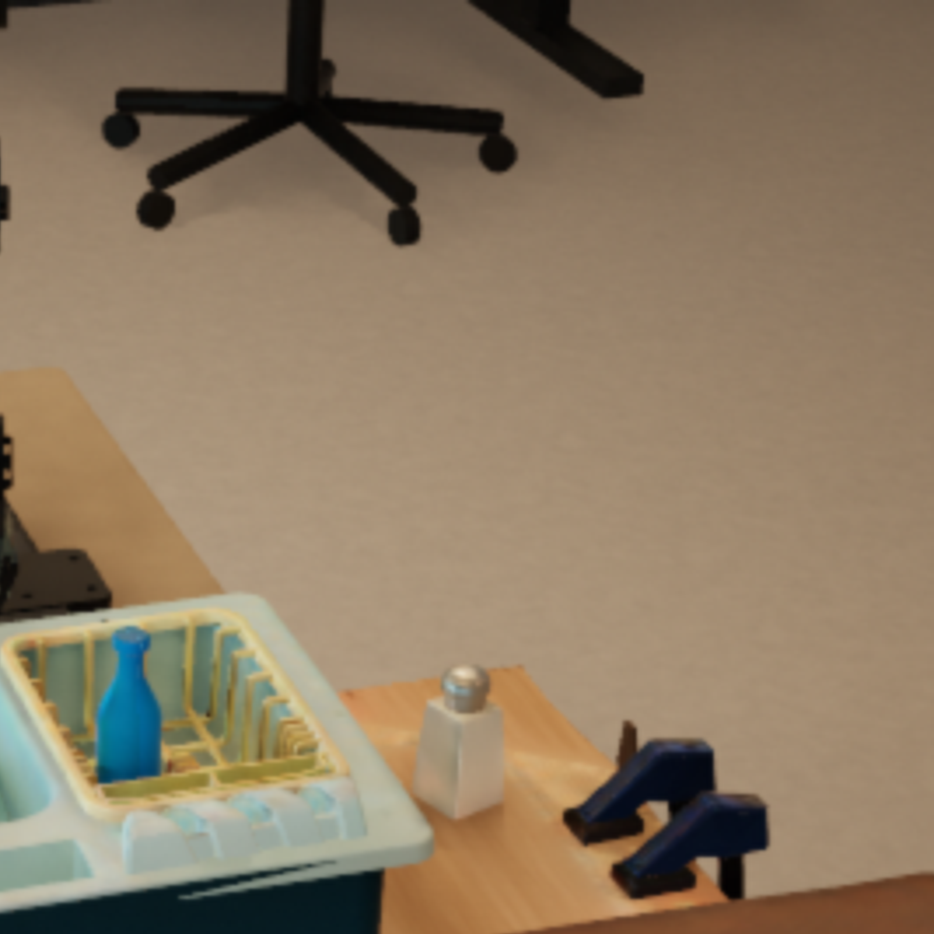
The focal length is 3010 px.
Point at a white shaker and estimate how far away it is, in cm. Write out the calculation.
Pixel: (446, 753)
Edge pixels: (458, 664), (458, 817)
Size in pixels = 817 − 664 = 153 px
Actual size ≈ 8.1 cm
Distance from the camera = focal length × actual size / size in pixels = 3010 × 8.1 / 153 = 159.4 cm
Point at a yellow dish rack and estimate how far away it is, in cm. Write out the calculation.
Pixel: (229, 778)
Edge pixels: (38, 732), (296, 690)
Size in pixels = √((296 − 38)² + (732 − 690)²) = 261 px
Actual size ≈ 13.3 cm
Distance from the camera = focal length × actual size / size in pixels = 3010 × 13.3 / 261 = 153.4 cm
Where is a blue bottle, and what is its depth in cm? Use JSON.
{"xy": [127, 736], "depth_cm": 141.7}
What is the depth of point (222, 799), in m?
1.403
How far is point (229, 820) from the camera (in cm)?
136.8
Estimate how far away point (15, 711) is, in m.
1.487
